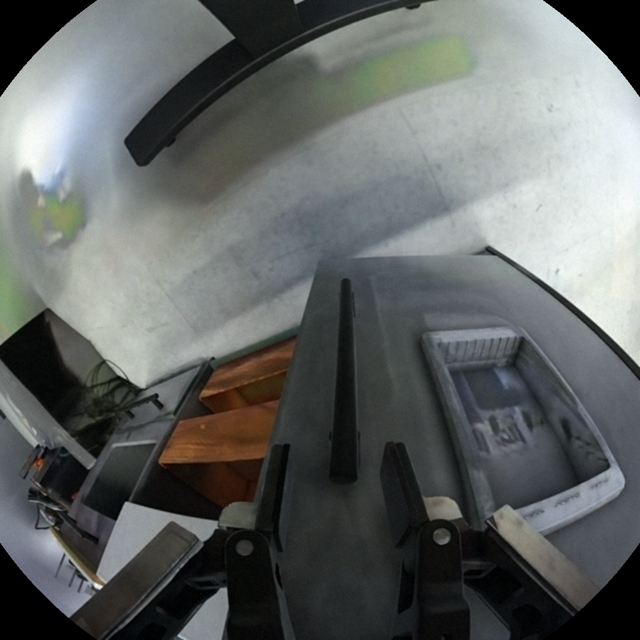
1. I want to know how far point (469, 437) is from the camera.
Somewhere near 0.121 m.
2. I want to know how far point (267, 103) is from the camera.
Somewhere near 0.349 m.
3. I want to know how far point (281, 530) is from the camera.
Somewhere near 0.063 m.
4. I want to know how far point (224, 442) is from the camera.
Somewhere near 0.338 m.
